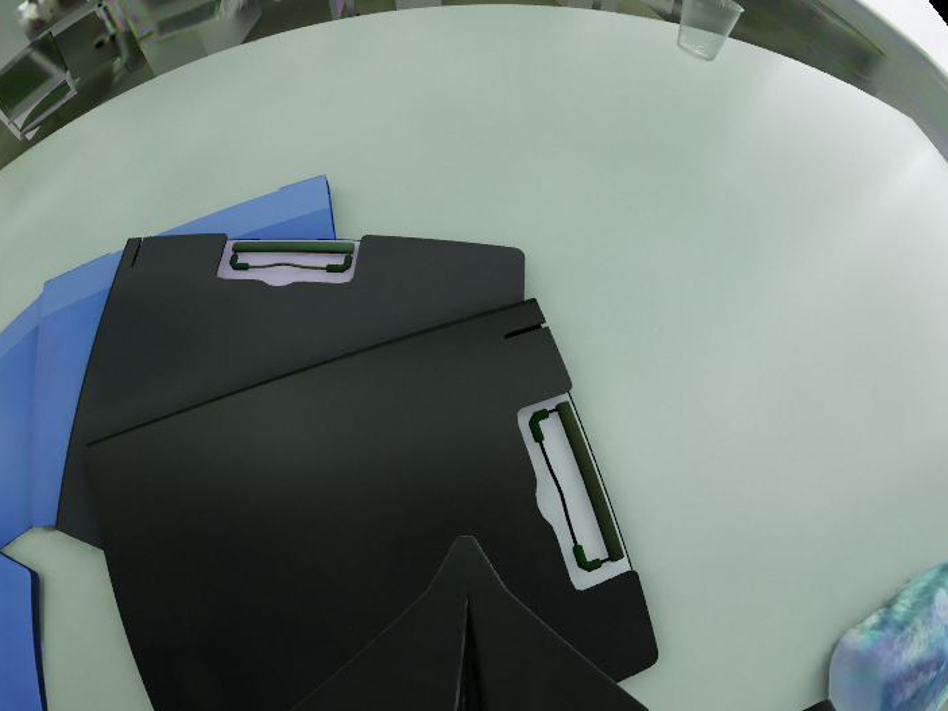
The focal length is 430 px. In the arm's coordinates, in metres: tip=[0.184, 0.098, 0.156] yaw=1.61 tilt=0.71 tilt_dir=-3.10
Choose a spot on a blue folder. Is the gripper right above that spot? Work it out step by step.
Blue folder: at (4, 583)
Going straight down, the gripper lands at: (463, 547)
Offset right in the image ~ -0.386 m
Offset up in the image ~ -0.086 m
Image right, in the arm's axes = (cos(yaw), sin(yaw)) = (cos(1.61), sin(1.61)) = (-0.039, 0.999)
Image up, in the arm's axes = (-sin(yaw), cos(yaw)) = (-0.999, -0.039)
Move = offset right * image right + offset up * image up = -0.386 * (-0.039, 0.999) + (-0.086) * (-0.999, -0.039) = (0.101, -0.382) m
New position = tip + move = (0.184, 0.098) + (0.101, -0.382) = (0.285, -0.284) m
Length of the move = sqrt(0.101**2 + (-0.382)**2) = 0.395 m
Lined up (within 0.02 m)? 0.395 >= 0.02, so no
